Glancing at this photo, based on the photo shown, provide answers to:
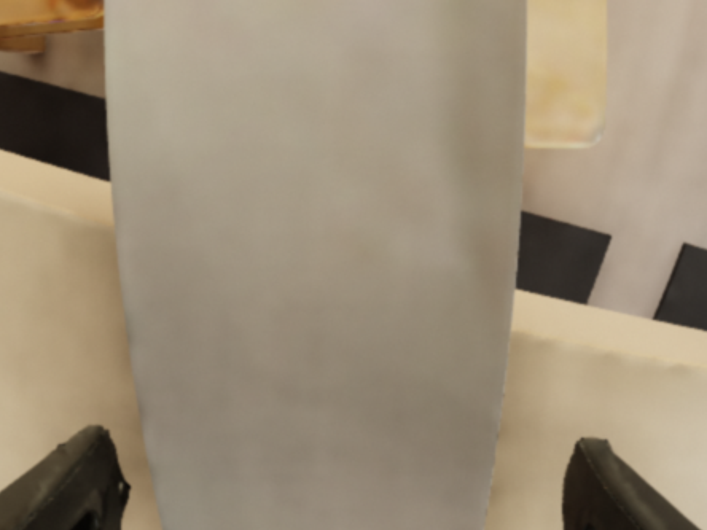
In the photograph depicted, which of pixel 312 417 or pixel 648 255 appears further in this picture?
pixel 648 255

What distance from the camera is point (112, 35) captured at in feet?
0.22

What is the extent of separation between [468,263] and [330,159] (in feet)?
0.07

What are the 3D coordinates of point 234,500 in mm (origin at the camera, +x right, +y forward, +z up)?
(-18, 88, -37)

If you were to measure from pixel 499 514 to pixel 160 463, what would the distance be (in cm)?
7.0

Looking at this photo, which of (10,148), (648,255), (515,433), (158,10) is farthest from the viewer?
(648,255)

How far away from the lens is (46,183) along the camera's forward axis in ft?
0.35

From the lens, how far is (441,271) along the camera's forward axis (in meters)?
0.08

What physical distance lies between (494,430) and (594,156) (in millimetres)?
841

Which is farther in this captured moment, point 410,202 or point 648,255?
point 648,255

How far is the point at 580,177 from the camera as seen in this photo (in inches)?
33.28

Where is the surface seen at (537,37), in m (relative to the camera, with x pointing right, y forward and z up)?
(0.123, 0.370, 0.148)

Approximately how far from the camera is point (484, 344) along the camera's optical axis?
7.9 centimetres

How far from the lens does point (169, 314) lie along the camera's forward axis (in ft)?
0.26

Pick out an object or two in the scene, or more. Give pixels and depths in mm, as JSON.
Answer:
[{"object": "grey power bank", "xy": [327, 228], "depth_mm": 74}]

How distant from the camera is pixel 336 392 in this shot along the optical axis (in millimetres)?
82

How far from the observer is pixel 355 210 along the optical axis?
0.241ft

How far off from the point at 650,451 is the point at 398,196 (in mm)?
84
